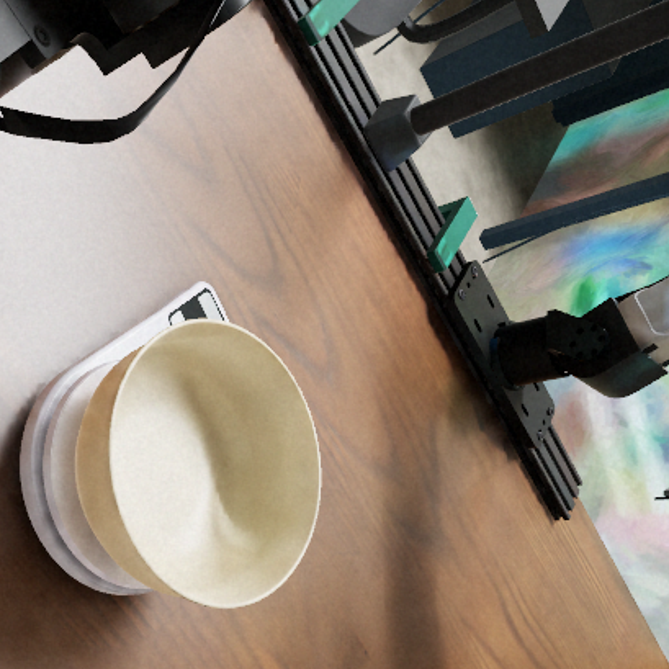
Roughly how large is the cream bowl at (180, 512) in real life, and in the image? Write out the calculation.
Physical size ≈ 16.5 cm
Opposite edges: (197, 318), (197, 603)
Size in the image = 603 - 318 = 285 px
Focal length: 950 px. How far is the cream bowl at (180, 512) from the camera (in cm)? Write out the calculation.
Depth = focal length * physical size / size in the image = 950 * 16.5 / 285 = 55.0 cm
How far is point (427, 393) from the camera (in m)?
0.893
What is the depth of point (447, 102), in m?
0.796
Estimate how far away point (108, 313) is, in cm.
62.8
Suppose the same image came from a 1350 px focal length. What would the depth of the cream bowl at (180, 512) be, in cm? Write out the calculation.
Depth = focal length * physical size / size in the image = 1350 * 16.5 / 285 = 78.2 cm
